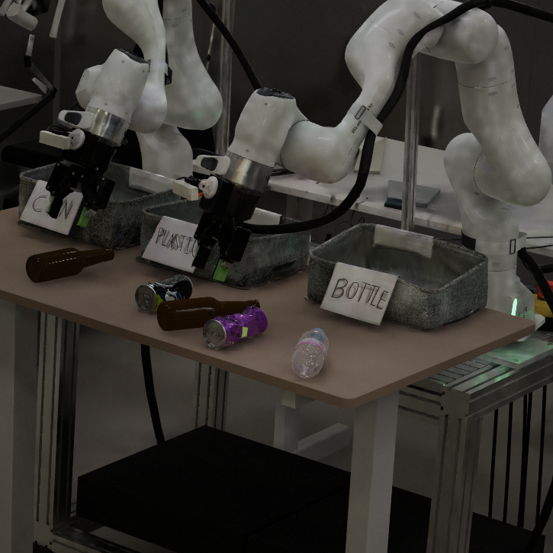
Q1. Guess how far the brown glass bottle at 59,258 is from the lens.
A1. From the lens, the brown glass bottle at 59,258 is about 13.0 ft away.

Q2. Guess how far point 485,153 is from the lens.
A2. From the lens, point 485,153 is about 13.2 ft away.

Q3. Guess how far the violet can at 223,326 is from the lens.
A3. From the lens, the violet can at 223,326 is about 11.9 ft away.

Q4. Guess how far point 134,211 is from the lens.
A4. From the lens, point 134,211 is about 13.8 ft away.

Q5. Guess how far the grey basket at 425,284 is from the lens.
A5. From the lens, the grey basket at 425,284 is about 13.2 ft away.

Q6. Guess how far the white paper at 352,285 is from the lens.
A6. From the lens, the white paper at 352,285 is about 12.6 ft away.

